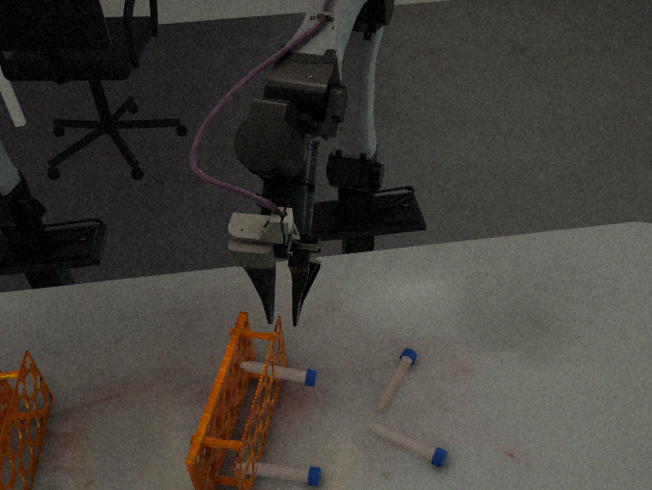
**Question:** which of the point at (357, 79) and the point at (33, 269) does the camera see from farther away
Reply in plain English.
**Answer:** My answer is the point at (33, 269).

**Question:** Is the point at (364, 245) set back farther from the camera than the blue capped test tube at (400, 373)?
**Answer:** yes

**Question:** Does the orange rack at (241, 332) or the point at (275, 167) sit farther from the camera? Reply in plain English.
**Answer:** I'd go with the orange rack at (241, 332).

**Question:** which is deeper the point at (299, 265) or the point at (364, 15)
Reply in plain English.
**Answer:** It's the point at (364, 15).

